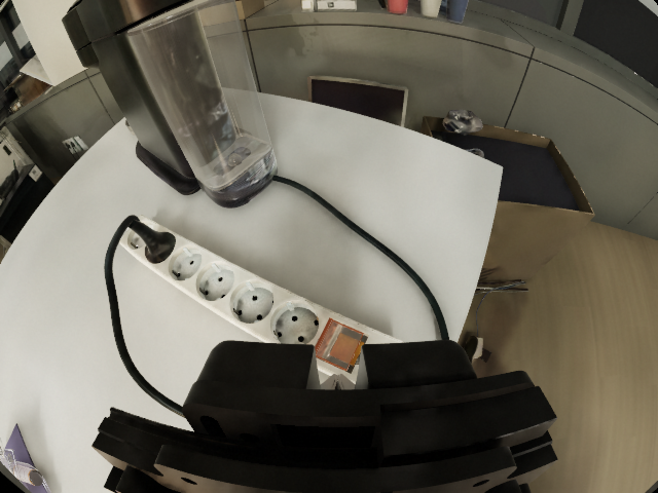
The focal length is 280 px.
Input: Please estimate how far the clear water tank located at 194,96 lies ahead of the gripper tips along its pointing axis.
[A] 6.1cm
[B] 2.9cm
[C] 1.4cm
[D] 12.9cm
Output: D
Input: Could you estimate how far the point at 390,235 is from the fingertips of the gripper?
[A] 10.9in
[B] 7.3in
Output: B
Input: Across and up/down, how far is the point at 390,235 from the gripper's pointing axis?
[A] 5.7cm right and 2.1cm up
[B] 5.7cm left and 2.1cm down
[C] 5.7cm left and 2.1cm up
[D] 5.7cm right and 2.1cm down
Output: A
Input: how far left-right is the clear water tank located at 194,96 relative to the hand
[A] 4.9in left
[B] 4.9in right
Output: A
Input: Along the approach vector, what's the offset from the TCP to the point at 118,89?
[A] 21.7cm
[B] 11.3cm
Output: A
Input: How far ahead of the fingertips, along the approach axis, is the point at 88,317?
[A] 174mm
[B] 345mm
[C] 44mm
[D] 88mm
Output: D
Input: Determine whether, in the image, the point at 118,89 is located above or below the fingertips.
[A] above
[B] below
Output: A
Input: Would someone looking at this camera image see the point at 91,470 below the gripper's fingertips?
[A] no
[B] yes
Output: B
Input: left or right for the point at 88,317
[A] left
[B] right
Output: A
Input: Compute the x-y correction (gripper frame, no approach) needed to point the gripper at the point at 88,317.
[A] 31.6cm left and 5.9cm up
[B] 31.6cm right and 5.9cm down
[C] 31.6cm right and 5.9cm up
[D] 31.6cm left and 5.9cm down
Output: D
